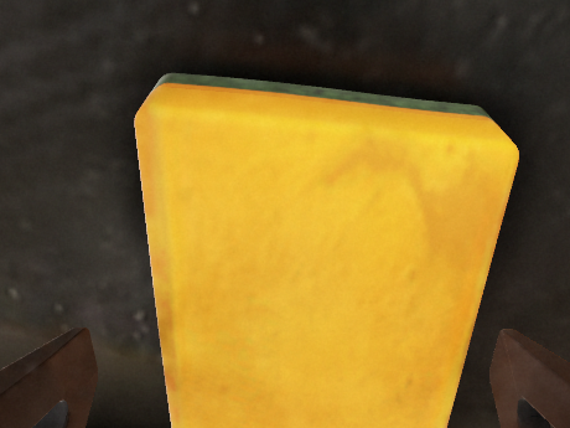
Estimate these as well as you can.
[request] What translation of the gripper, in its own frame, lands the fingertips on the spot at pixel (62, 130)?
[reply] 5.0 centimetres to the left, then 4.3 centimetres up, then 2.3 centimetres forward
